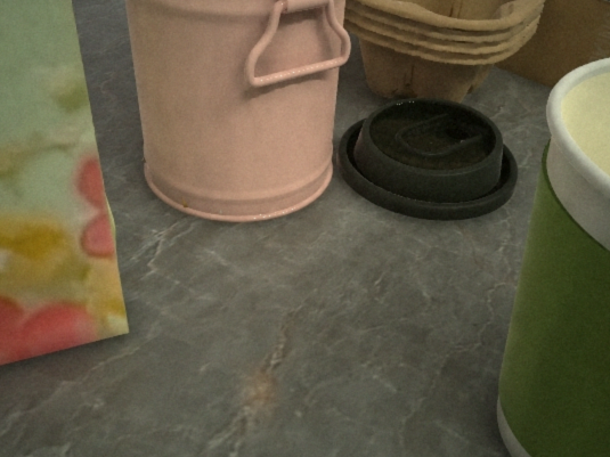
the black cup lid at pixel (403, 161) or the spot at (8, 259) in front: the spot at (8, 259)
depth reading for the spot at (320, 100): 0.260 m
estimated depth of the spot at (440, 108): 0.331 m
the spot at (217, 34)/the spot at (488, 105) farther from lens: the spot at (488, 105)
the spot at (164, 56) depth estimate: 0.235 m
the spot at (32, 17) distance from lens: 0.144 m
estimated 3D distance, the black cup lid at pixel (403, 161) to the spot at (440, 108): 0.058 m
